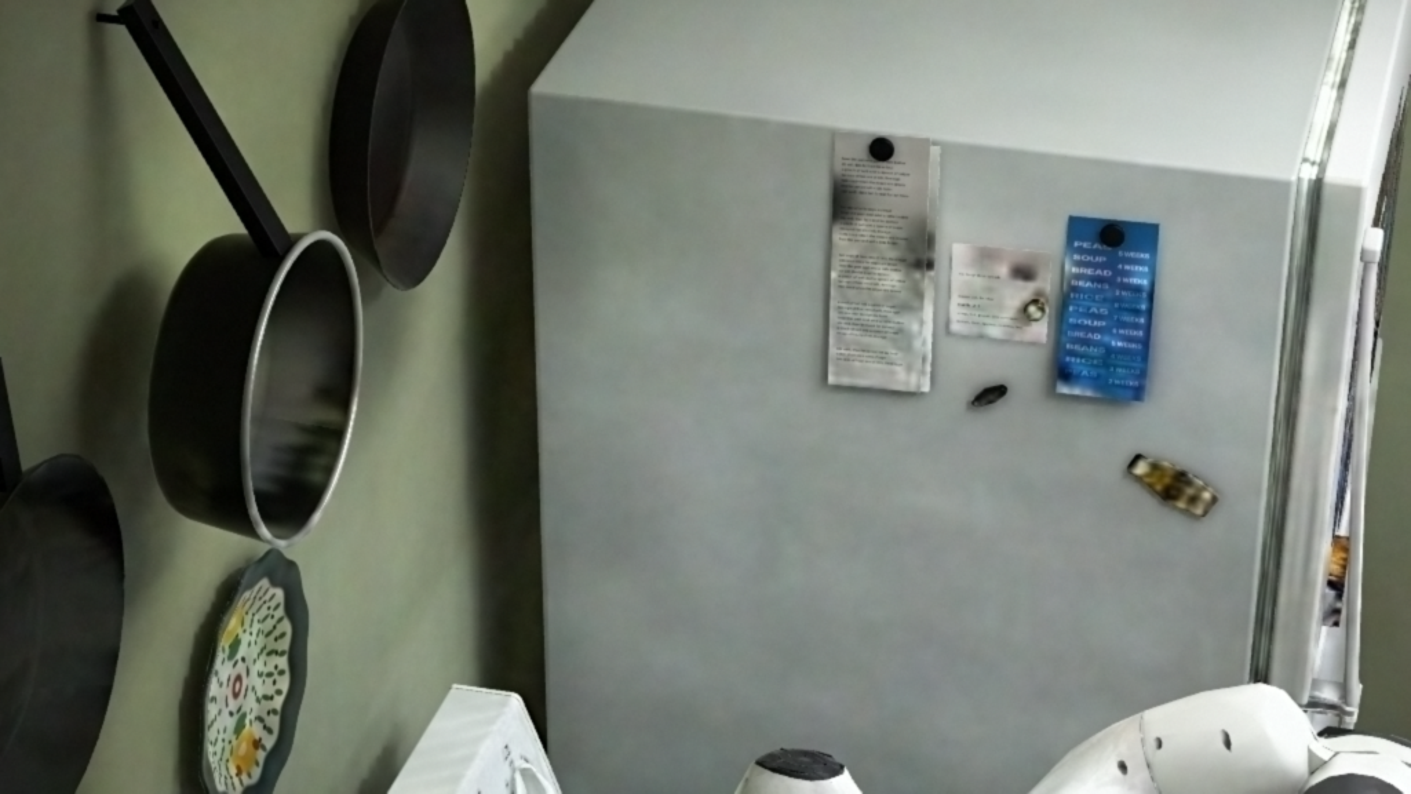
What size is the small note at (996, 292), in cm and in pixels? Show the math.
True size ≈ 8.6 cm
Endpoints: (951, 288), (1048, 297)
Size in pixels = √((1048 − 951)² + (297 − 288)²) = 97 px
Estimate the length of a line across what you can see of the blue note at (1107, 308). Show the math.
True size ≈ 7.8 cm
Endpoints: (1062, 305), (1151, 312)
Size in pixels = √((1151 − 1062)² + (312 − 305)²) = 89 px
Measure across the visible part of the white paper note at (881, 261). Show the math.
True size ≈ 9.4 cm
Endpoints: (830, 259), (935, 264)
Size in pixels = √((935 − 830)² + (264 − 259)²) = 105 px
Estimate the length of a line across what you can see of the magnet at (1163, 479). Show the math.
True size ≈ 8.5 cm
Endpoints: (1129, 463), (1215, 505)
Size in pixels = √((1215 − 1129)² + (505 − 463)²) = 96 px
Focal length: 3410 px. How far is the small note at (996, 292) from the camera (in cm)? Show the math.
Depth = focal length × true size ÷ size in pixels = 3410 × 8.6 ÷ 97 = 302.3 cm
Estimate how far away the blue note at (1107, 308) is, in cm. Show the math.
Depth = focal length × true size ÷ size in pixels = 3410 × 7.8 ÷ 89 = 298.9 cm
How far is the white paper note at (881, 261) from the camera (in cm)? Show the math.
Depth = focal length × true size ÷ size in pixels = 3410 × 9.4 ÷ 105 = 305.3 cm
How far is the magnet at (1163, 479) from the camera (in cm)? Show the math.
Depth = focal length × true size ÷ size in pixels = 3410 × 8.5 ÷ 96 = 301.9 cm
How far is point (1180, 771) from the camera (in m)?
2.540
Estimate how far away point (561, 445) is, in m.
3.190
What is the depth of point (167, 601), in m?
2.543
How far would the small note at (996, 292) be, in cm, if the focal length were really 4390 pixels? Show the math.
Depth = focal length × true size ÷ size in pixels = 4390 × 8.6 ÷ 97 = 389.2 cm
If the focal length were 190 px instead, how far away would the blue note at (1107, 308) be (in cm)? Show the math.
Depth = focal length × true size ÷ size in pixels = 190 × 7.8 ÷ 89 = 16.7 cm
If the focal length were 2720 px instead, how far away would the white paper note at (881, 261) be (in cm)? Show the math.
Depth = focal length × true size ÷ size in pixels = 2720 × 9.4 ÷ 105 = 243.5 cm
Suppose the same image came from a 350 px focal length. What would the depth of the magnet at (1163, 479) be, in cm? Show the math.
Depth = focal length × true size ÷ size in pixels = 350 × 8.5 ÷ 96 = 31.0 cm
